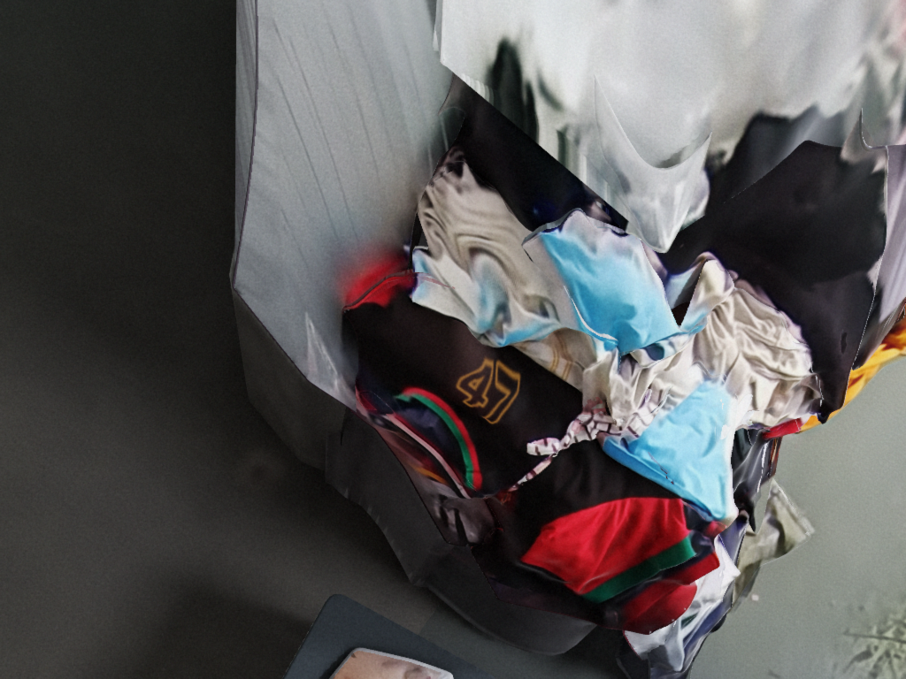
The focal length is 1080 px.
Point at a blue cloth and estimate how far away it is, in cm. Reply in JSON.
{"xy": [615, 282], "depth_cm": 142.9}
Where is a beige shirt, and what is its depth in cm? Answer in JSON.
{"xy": [748, 331], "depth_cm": 157.0}
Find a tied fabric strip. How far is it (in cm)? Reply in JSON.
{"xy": [592, 423], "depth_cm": 143.7}
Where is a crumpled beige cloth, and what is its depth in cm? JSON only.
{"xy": [499, 261], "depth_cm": 150.3}
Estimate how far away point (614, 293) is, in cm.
142.5
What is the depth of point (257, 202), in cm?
153.4
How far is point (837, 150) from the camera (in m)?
1.578
